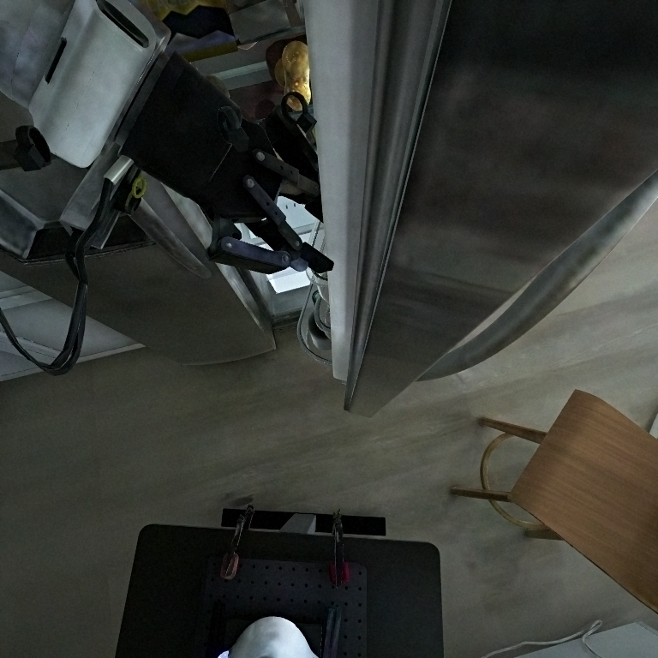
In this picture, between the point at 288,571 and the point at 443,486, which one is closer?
the point at 288,571

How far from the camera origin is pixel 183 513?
1.398 meters

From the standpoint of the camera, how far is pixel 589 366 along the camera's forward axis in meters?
1.547

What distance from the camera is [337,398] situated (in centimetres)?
152.5

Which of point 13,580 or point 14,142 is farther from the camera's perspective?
point 13,580

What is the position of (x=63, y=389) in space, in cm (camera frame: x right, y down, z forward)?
(-115.0, 26.2, 156.1)

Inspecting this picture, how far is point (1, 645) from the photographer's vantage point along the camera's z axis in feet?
4.187

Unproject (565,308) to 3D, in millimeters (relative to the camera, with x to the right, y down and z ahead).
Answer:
(1075, -95, 1632)

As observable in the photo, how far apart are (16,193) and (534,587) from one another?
1860 mm

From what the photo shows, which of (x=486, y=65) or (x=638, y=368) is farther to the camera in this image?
(x=638, y=368)

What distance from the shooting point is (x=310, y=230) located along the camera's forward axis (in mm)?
1103

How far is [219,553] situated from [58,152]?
75.8cm

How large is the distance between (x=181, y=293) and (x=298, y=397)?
77.7 cm

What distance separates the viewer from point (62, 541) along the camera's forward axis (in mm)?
1376

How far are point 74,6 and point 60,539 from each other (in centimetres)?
179.1

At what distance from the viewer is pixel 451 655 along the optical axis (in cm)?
124.2

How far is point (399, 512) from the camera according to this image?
138.4 centimetres
